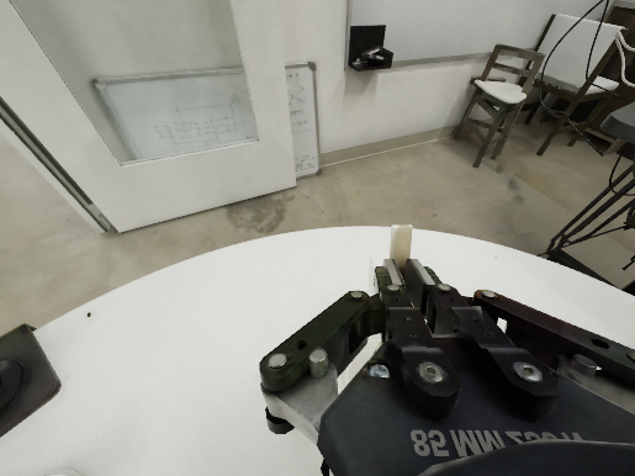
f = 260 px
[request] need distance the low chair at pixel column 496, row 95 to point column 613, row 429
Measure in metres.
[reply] 1.992 meters.
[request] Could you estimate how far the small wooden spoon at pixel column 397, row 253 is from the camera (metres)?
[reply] 0.157 meters.
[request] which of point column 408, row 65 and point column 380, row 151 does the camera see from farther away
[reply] Point column 380, row 151.
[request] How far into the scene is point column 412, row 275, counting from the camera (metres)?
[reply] 0.145 meters.
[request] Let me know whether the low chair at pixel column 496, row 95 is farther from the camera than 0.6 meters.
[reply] Yep.
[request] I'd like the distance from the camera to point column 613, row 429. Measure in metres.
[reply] 0.053 meters.
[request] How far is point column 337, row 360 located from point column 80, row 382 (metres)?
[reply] 0.247 meters.
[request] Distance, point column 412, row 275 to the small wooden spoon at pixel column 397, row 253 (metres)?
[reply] 0.018 meters.
